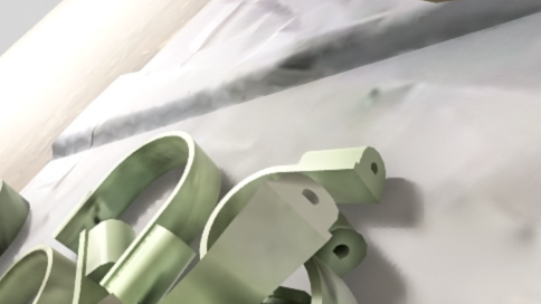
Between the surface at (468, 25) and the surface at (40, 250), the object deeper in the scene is the surface at (40, 250).
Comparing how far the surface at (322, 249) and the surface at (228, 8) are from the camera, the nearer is the surface at (322, 249).
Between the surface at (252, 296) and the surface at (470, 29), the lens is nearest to the surface at (252, 296).
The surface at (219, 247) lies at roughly 5 inches from the camera.
